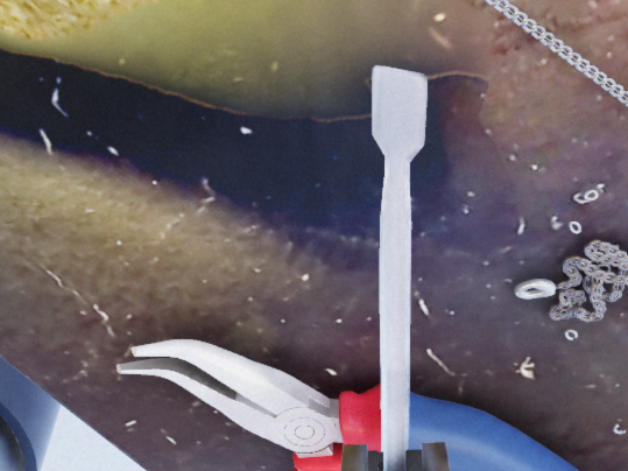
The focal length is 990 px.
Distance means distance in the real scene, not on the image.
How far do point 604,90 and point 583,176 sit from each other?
25 mm

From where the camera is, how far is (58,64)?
9.48 inches

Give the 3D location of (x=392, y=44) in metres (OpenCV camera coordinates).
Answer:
(0.019, -0.046, 0.236)

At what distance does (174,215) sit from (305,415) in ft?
0.227

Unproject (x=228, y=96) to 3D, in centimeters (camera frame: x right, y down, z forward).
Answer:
(-2.1, -3.4, 24.5)

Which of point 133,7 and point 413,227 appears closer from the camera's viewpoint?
point 133,7

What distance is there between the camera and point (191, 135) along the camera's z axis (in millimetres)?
252

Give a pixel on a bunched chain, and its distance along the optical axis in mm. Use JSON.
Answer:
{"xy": [571, 294], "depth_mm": 275}

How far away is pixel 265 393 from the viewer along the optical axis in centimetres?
28.0

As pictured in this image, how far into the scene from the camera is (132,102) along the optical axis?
246 mm

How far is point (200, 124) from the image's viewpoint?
250 millimetres

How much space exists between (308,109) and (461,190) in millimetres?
47

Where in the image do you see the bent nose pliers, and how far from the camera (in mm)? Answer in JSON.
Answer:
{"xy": [237, 395], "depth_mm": 284}

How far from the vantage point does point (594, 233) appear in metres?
0.267

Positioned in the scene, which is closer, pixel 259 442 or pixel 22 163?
pixel 22 163

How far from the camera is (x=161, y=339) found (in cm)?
29.3

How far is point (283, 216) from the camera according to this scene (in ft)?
0.872

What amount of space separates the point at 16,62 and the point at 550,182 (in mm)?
137
